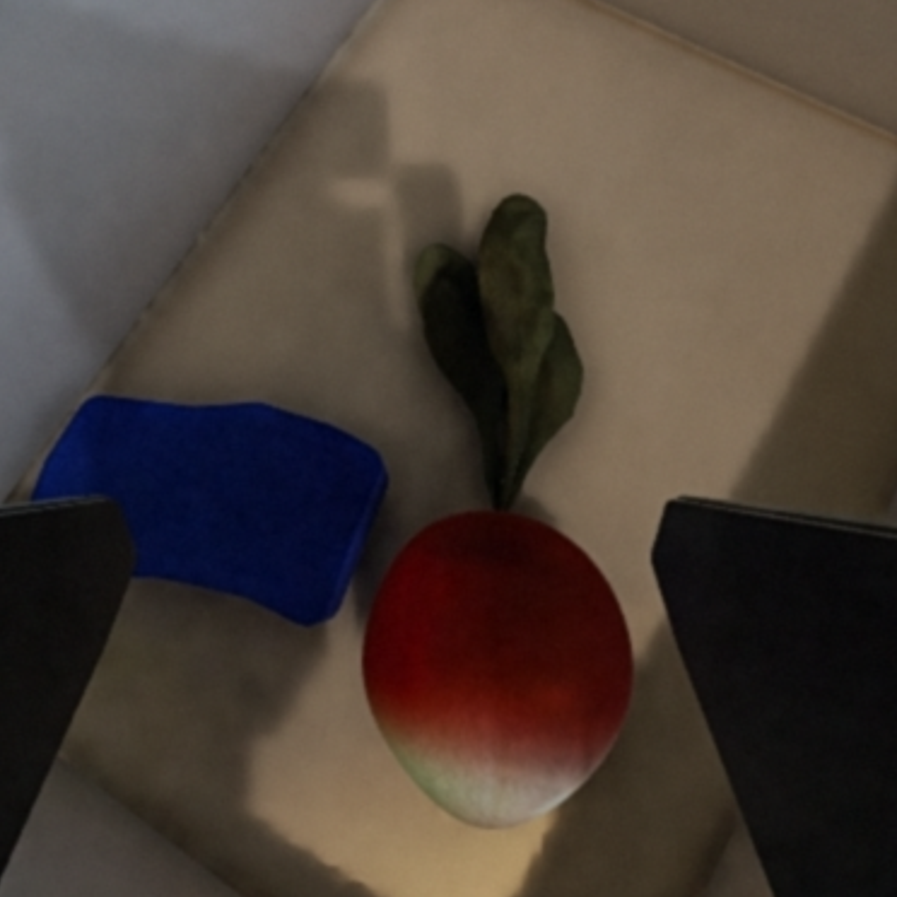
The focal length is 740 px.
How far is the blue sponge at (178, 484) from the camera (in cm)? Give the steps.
Actual span: about 11.0 cm
Edges: (51, 449), (366, 537)
Apparent span = sqrt((366 - 51)^2 + (537 - 449)^2) = 327 px
Distance = focal length * actual span / apparent span = 740 * 11.0 / 327 = 24.9 cm
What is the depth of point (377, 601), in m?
0.21
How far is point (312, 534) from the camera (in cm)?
23.4
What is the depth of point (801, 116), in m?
0.30
